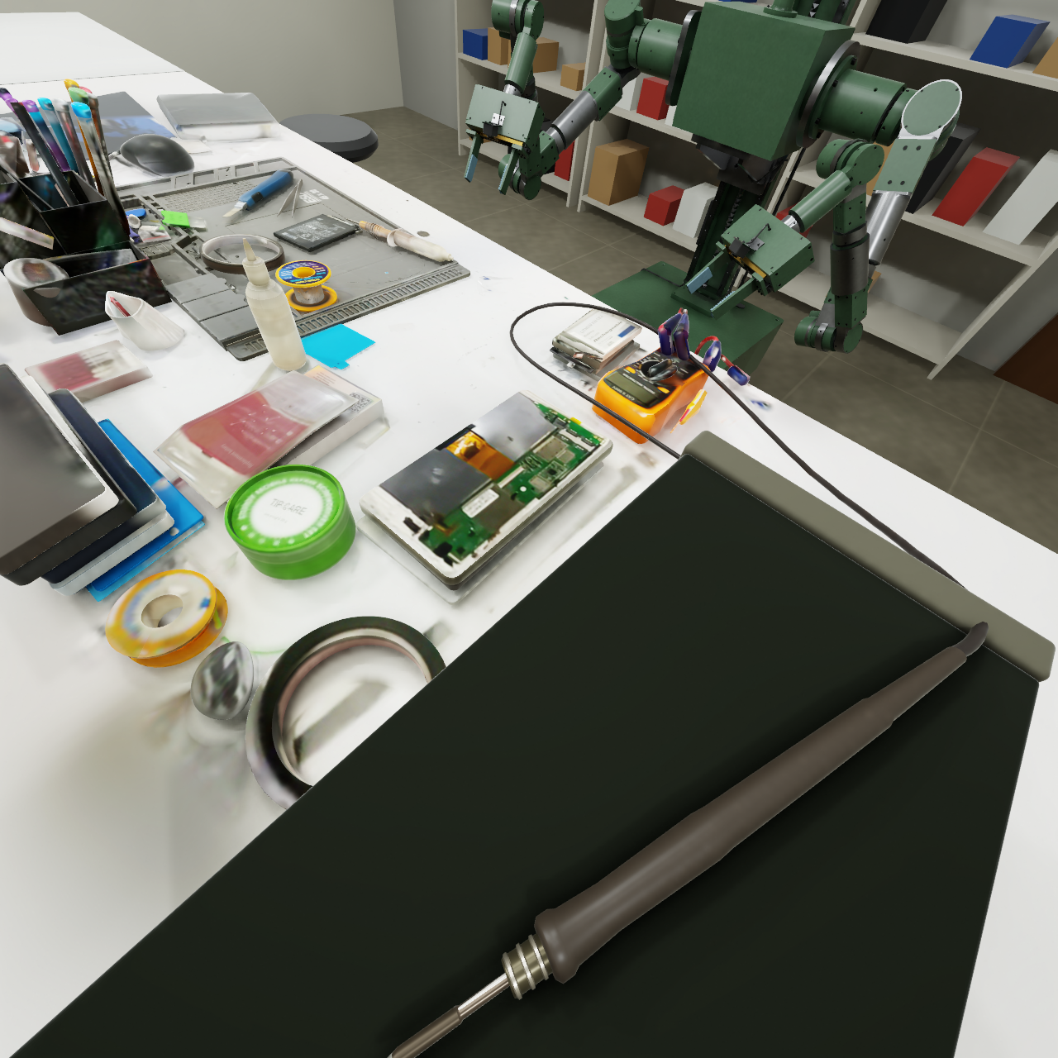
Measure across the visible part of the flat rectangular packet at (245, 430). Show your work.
True size ≈ 13.1 cm
Endpoints: (183, 479), (314, 379)
Size in pixels = sqrt((314 - 183)^2 + (479 - 379)^2) = 165 px
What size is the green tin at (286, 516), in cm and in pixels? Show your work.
True size ≈ 8.3 cm
Endpoints: (269, 468), (309, 577)
Size in pixels = sqrt((309 - 269)^2 + (577 - 468)^2) = 116 px
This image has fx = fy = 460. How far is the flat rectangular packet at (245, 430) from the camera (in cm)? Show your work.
Depth = focal length * true size / size in pixels = 460 * 13.1 / 165 = 36.5 cm
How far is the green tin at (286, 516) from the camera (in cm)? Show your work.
Depth = focal length * true size / size in pixels = 460 * 8.3 / 116 = 32.9 cm
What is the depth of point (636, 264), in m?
2.246
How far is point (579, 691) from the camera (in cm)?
12.5
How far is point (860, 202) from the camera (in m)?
0.783
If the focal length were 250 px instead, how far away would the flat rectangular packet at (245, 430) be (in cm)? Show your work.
Depth = focal length * true size / size in pixels = 250 * 13.1 / 165 = 19.8 cm
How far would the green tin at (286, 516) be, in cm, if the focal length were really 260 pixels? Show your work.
Depth = focal length * true size / size in pixels = 260 * 8.3 / 116 = 18.6 cm
